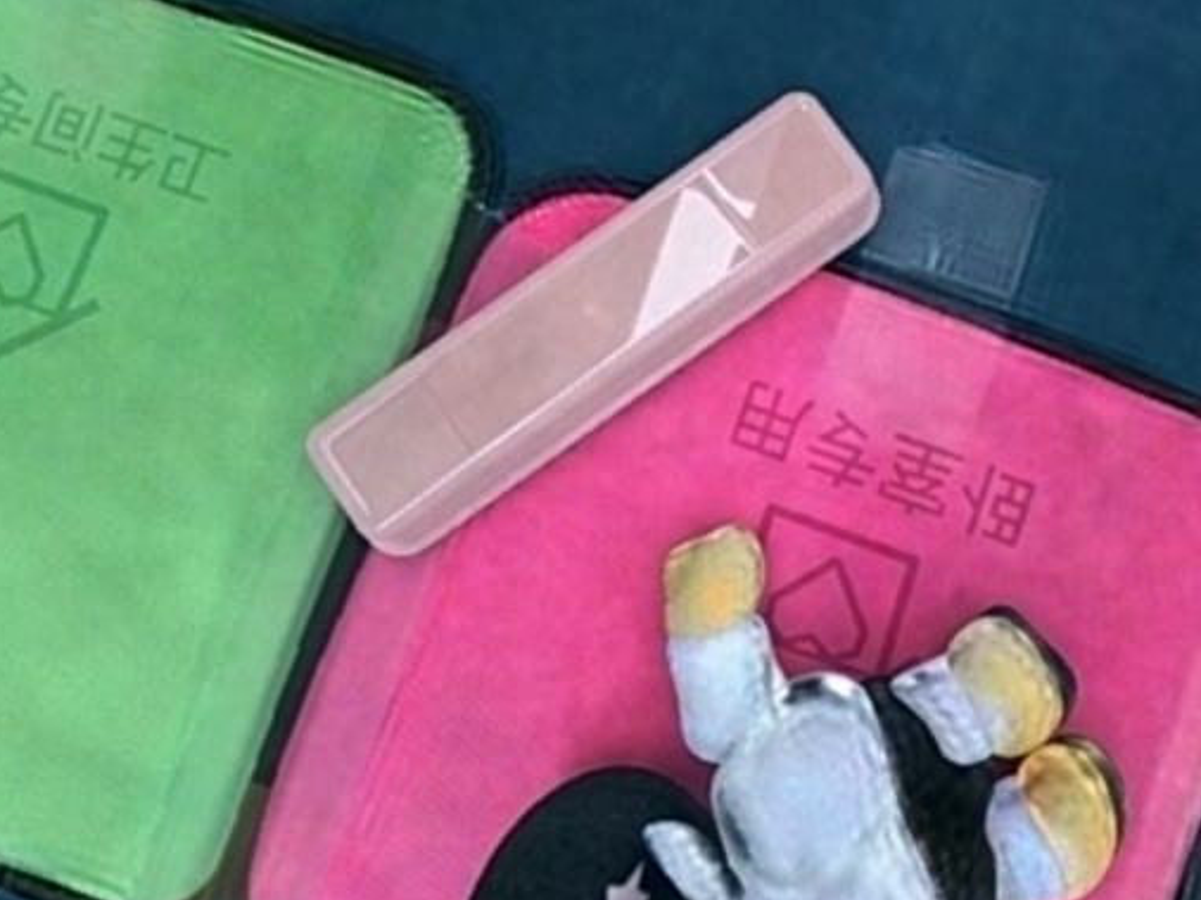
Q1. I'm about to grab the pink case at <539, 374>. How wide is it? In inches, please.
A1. approximately 1.8 inches

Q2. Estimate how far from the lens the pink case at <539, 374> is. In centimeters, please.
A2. approximately 23.3 centimeters

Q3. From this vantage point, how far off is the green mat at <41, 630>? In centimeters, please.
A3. approximately 25.6 centimeters

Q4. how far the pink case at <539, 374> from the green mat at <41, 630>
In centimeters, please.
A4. approximately 19.2 centimeters

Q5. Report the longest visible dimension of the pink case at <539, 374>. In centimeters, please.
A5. approximately 18.9 centimeters

